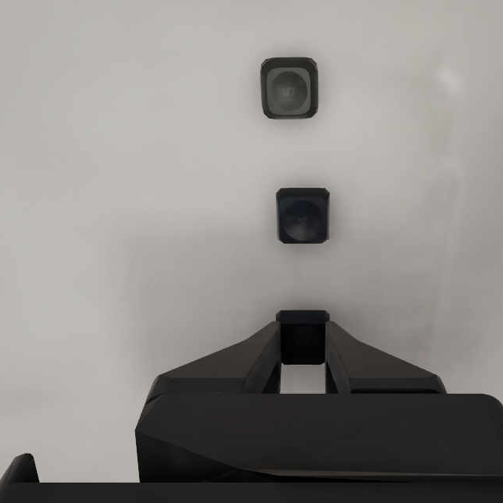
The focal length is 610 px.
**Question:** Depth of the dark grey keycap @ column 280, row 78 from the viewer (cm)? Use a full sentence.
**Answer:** The dark grey keycap @ column 280, row 78 appears at a camera distance of 18.1 centimeters.

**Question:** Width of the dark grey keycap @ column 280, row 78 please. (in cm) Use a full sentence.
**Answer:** Measured across, the dark grey keycap @ column 280, row 78 comes to 1.7 centimeters.

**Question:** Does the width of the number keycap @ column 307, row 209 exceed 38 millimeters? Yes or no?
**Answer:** no

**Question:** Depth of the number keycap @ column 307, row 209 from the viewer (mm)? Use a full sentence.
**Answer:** The range from the camera to the number keycap @ column 307, row 209 is 197 millimeters.

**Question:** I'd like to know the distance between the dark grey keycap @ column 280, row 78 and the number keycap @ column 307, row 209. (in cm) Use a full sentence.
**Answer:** The distance separating the dark grey keycap @ column 280, row 78 and the number keycap @ column 307, row 209 is roughly 4.2 centimeters.

